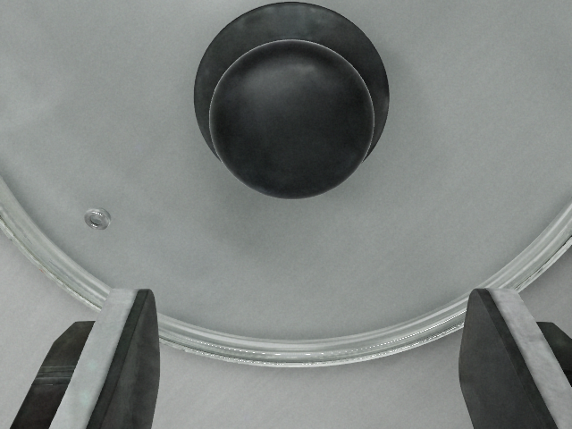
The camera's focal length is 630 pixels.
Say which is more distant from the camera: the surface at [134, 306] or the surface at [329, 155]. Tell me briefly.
It would be the surface at [329, 155].
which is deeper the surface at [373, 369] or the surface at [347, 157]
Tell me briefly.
I think the surface at [373, 369].
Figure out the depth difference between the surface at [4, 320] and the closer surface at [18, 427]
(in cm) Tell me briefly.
Roughly 19.6 cm farther from the camera.
